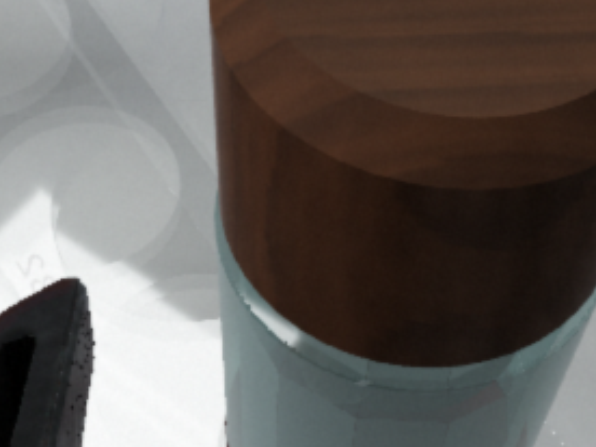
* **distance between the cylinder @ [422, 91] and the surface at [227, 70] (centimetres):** 1.1
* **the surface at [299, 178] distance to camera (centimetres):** 6.8
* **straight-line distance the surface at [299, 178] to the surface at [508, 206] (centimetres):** 1.1
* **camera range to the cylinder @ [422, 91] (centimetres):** 6.3
